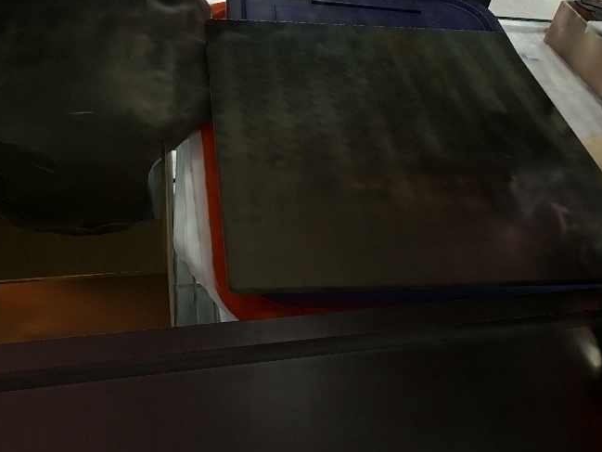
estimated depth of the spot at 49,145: 0.435 meters.
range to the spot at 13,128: 0.436 meters.
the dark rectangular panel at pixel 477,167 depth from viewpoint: 0.444 meters.
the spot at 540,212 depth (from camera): 0.419 meters.
